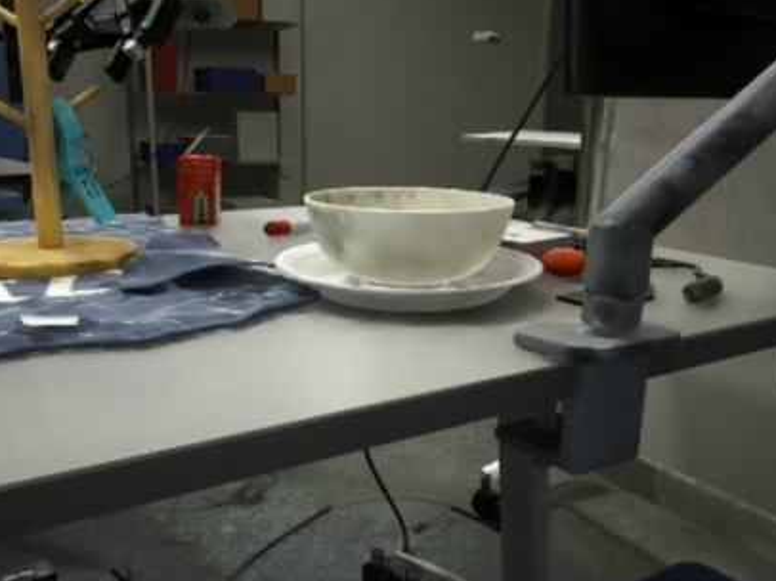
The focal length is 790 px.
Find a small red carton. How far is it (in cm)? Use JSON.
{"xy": [203, 178], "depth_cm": 99.5}
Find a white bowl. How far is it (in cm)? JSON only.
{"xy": [413, 226], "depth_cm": 59.2}
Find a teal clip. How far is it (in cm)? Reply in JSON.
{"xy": [73, 150], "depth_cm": 75.6}
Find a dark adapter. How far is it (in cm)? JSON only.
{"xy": [710, 287], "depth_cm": 64.6}
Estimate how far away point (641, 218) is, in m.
0.48
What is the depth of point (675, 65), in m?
0.69
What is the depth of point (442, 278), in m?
0.63
